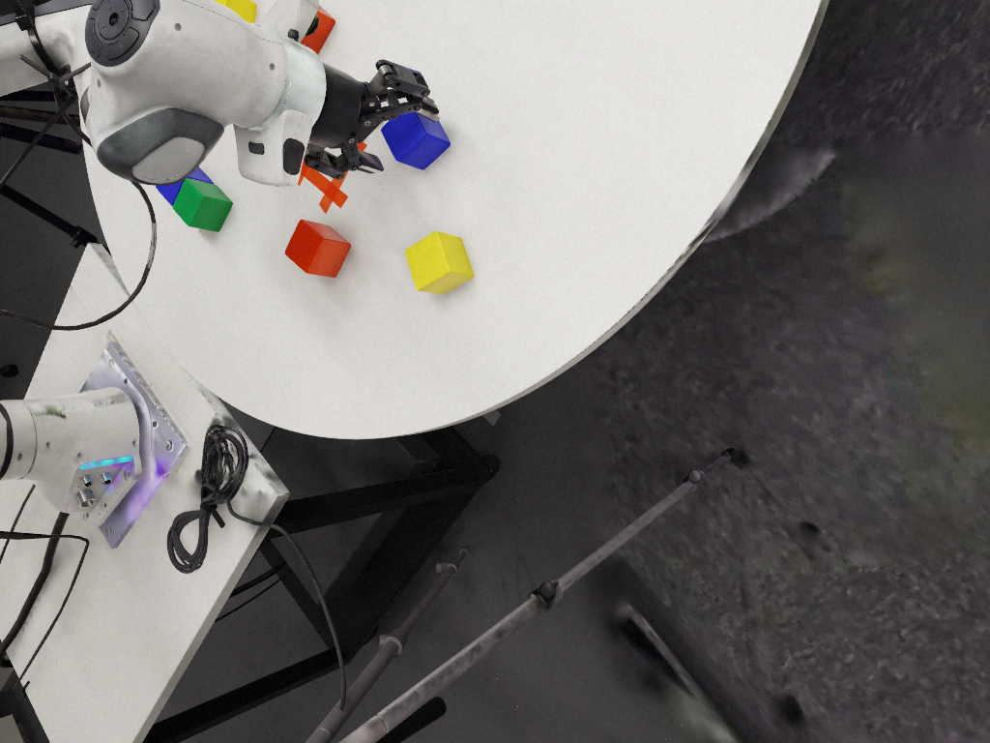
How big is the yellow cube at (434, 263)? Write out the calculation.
Physical span ≈ 6.6 cm
Endpoints: (410, 272), (466, 253)
Apparent span = √((466 − 410)² + (272 − 253)²) = 59 px
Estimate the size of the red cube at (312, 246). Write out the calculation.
Physical span ≈ 6.9 cm
Endpoints: (292, 236), (344, 262)
Apparent span = √((344 − 292)² + (262 − 236)²) = 58 px
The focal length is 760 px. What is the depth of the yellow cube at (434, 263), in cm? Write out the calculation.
Depth = focal length × physical span / apparent span = 760 × 6.6 / 59 = 85.0 cm
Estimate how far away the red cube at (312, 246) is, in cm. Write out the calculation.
Depth = focal length × physical span / apparent span = 760 × 6.9 / 58 = 90.4 cm
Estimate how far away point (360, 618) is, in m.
1.76
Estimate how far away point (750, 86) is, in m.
0.68
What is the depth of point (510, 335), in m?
0.82
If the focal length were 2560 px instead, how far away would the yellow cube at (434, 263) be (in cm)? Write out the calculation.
Depth = focal length × physical span / apparent span = 2560 × 6.6 / 59 = 286.4 cm
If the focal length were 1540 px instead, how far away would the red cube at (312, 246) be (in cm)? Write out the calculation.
Depth = focal length × physical span / apparent span = 1540 × 6.9 / 58 = 183.2 cm
